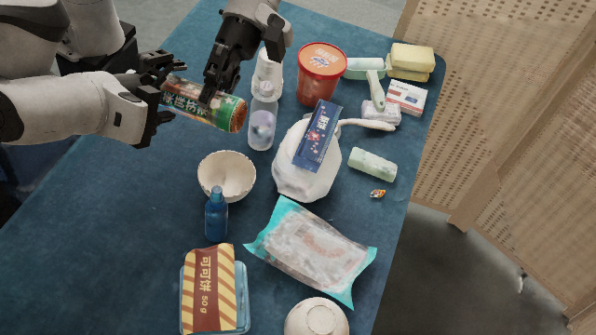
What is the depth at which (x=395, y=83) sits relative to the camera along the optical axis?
1374 mm

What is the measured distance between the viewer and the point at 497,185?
1864 mm

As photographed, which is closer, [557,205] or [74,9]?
[74,9]

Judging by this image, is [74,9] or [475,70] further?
[475,70]

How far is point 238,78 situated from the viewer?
1.012 m

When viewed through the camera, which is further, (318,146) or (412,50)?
(412,50)

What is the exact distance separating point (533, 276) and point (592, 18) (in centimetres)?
99.4

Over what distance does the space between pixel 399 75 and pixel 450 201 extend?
31.23 inches

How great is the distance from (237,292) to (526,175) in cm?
119.9

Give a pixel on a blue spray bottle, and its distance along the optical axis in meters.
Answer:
[213, 215], 0.975 meters

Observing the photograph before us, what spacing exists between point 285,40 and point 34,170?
2.263ft

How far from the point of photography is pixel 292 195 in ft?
3.555

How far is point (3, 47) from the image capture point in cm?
68.5

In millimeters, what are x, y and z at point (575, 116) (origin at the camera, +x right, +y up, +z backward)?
(781, 143, -1530)

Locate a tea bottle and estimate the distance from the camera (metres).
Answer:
(223, 107), 0.903 metres

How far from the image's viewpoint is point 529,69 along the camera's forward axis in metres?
1.508

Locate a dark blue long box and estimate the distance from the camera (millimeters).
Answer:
(308, 152), 1014 millimeters

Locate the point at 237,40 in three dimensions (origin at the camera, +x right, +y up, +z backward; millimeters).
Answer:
(-102, 217, -925)

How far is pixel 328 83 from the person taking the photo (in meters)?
1.238

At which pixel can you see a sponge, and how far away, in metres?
[411,76], 1.402 metres

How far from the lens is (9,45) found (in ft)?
2.244
